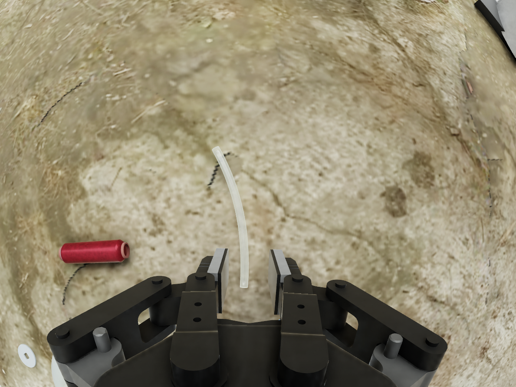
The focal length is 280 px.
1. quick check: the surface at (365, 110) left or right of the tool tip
right
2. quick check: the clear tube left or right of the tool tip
left
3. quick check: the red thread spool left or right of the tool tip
left
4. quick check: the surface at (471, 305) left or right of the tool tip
right
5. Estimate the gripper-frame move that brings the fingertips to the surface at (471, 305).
right by 201 mm, down by 49 mm, forward by 15 mm
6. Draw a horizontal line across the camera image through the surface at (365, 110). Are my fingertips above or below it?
below
